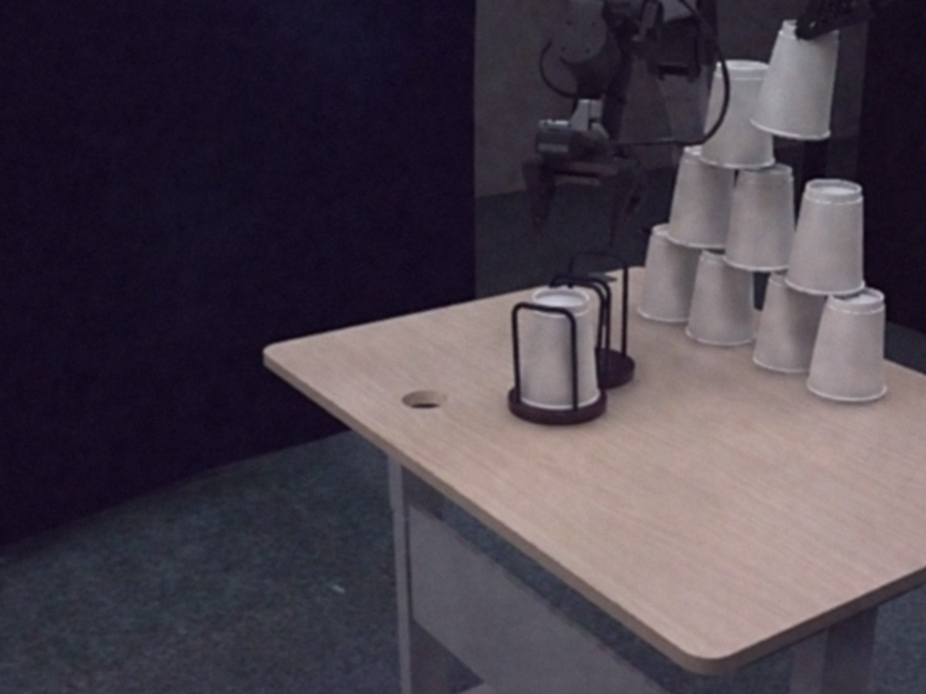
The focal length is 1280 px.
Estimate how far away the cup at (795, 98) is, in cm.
130.6
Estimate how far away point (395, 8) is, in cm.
258.2
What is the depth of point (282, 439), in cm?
273.3
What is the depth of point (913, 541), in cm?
112.3
